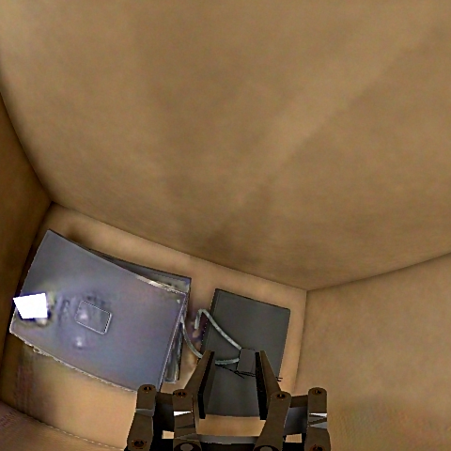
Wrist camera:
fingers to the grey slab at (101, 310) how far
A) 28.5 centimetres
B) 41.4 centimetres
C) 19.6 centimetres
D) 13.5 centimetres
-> C)
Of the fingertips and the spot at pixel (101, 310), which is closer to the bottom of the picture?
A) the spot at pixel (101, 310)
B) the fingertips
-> B)
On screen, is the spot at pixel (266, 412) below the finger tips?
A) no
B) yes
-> B)
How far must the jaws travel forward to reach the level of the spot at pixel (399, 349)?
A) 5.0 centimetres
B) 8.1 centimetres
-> B)
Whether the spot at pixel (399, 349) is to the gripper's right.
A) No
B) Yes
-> B)
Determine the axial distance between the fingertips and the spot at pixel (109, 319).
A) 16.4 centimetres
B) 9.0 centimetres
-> B)
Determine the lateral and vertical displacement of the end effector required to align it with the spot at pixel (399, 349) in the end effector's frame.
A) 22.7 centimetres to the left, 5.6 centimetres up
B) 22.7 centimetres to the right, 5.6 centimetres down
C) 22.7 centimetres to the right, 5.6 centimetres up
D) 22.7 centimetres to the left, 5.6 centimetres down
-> B)
